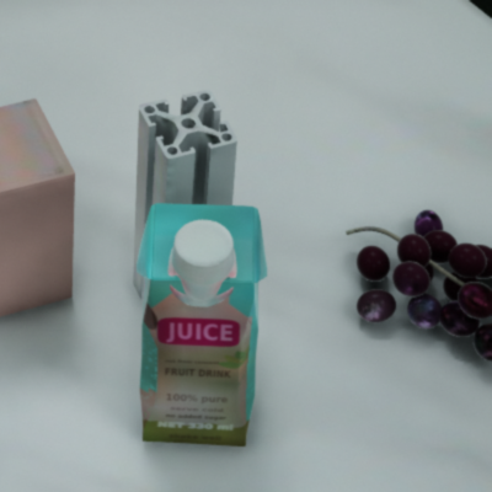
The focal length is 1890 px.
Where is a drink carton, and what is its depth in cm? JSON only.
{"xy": [180, 330], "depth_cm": 89.6}
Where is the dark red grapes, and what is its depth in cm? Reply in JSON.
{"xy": [421, 271], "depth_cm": 99.7}
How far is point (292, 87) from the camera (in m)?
1.141
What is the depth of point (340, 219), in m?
1.070
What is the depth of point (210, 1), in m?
1.193
